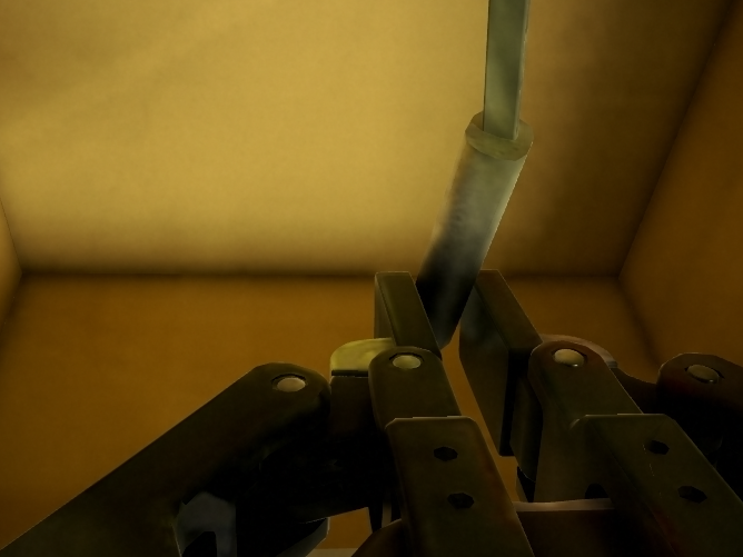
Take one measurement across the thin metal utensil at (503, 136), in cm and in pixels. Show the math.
True span ≈ 1.2 cm
Opposite edges: (466, 128), (532, 142)
Apparent span = √((532 − 466)² + (142 − 128)²) = 67 px
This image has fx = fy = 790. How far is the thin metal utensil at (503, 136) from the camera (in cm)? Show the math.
Depth = focal length × true span ÷ apparent span = 790 × 1.2 ÷ 67 = 14.1 cm
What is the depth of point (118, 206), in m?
0.426
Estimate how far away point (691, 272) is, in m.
0.393
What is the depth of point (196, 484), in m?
0.096
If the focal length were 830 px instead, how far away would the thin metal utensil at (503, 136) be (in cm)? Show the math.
Depth = focal length × true span ÷ apparent span = 830 × 1.2 ÷ 67 = 14.9 cm
